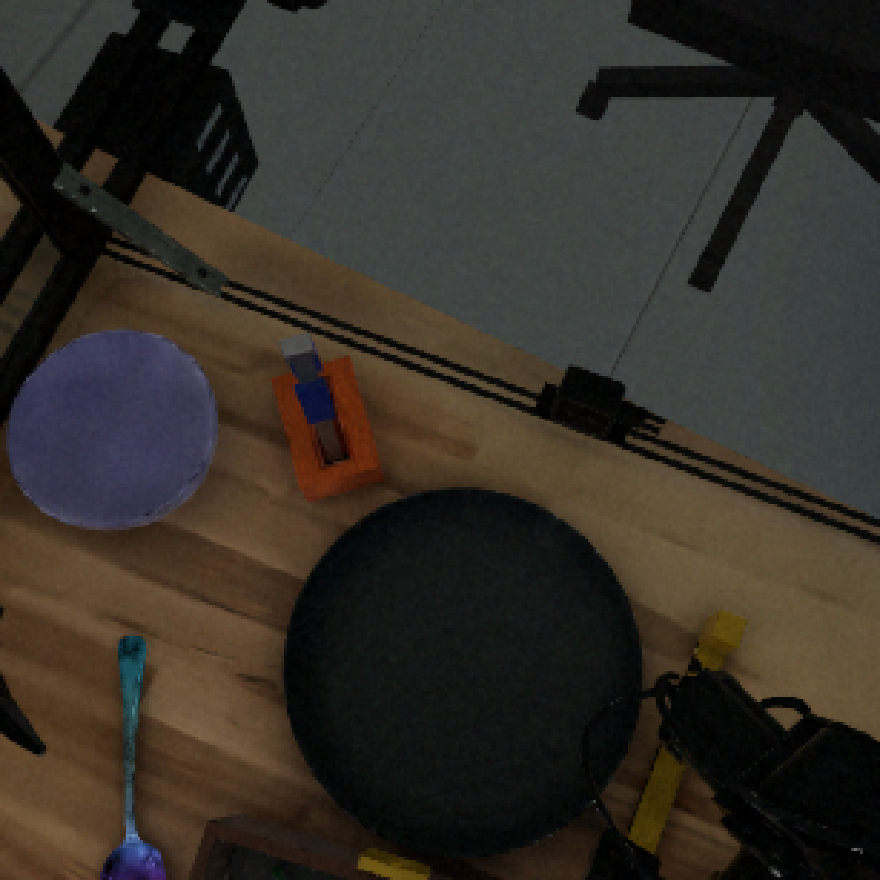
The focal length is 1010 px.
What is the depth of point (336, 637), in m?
0.739
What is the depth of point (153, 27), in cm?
91.1
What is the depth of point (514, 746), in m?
0.712
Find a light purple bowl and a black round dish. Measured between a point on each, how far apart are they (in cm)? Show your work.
Light purple bowl: pixel (118, 417), depth ≈ 79.9 cm
Black round dish: pixel (451, 611), depth ≈ 74.4 cm
Offset across the image ≈ 29.7 cm
Depth offset = 79.9 - 74.4 = 5.5 cm
Total distance = √(offset across the image² + depth offset²) = √(29.7² + 5.5²) = 30.2 cm
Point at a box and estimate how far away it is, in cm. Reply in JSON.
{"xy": [328, 861], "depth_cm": 59.8}
